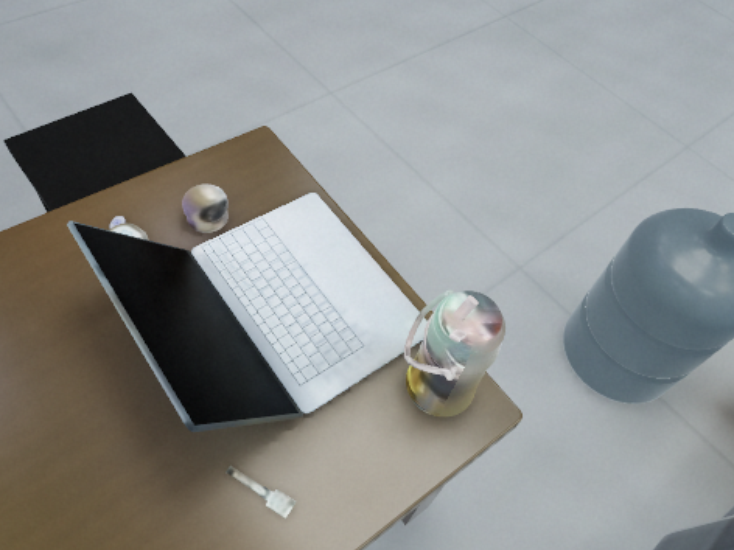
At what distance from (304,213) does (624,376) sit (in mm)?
770

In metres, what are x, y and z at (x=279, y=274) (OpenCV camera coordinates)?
(-0.136, -0.001, 0.940)

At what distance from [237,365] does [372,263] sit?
0.941 feet

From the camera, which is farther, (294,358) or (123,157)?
(123,157)

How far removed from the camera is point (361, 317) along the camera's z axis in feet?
3.00

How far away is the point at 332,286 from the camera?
93.8 cm

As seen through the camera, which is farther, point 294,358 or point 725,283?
point 725,283

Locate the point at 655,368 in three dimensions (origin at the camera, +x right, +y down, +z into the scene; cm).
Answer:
(58.0, 18.9, 122.4)

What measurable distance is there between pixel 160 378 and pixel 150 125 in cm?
73.4

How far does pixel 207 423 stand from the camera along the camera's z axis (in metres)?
0.65

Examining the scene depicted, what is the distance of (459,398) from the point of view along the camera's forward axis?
81.1 centimetres

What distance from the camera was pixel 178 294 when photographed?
0.82m

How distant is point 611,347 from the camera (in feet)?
4.12

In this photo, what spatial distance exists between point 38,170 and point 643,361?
1.22 meters

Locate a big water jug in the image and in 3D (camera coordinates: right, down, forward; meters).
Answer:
(661,281), at (0.528, 0.013, 1.089)

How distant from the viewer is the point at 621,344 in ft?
4.03

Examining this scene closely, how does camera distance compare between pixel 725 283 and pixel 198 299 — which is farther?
pixel 725 283

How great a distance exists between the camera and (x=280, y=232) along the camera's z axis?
3.235ft

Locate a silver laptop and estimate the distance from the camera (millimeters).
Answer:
(265, 355), 863 millimeters
